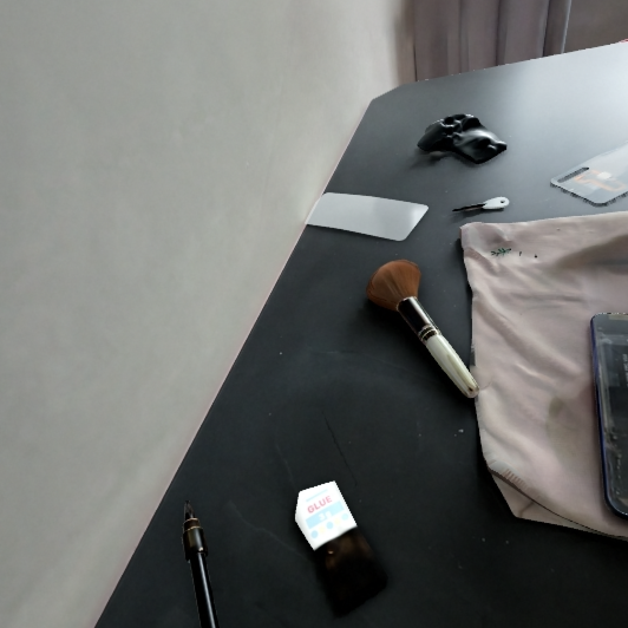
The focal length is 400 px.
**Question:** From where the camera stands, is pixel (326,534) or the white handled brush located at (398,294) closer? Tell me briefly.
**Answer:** Pixel (326,534), it seems.

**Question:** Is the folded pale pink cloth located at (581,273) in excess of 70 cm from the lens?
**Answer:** No.

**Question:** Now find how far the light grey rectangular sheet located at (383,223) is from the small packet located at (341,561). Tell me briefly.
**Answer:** That's roughly 37.4 cm.

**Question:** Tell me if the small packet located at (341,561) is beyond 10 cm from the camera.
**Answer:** Yes.

